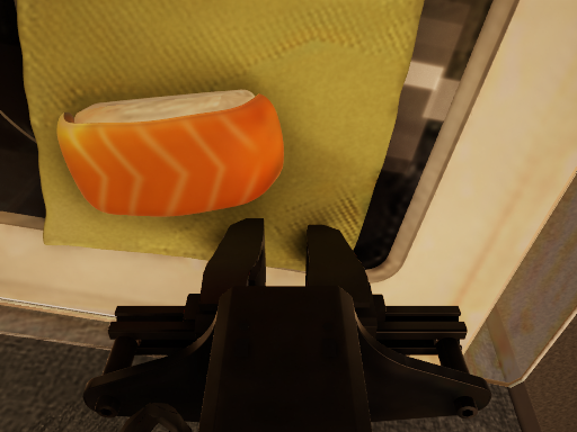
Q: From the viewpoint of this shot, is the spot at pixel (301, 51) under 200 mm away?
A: yes
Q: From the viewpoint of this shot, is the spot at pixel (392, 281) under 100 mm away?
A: no
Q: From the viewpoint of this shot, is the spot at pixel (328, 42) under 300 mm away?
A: yes
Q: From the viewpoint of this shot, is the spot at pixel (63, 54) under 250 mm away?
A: yes
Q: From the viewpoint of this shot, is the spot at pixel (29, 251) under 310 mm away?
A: yes
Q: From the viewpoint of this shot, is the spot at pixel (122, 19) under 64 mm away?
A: no
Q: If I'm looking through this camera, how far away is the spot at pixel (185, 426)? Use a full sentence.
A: The z-distance from the camera to the spot at pixel (185, 426) is 96 mm.
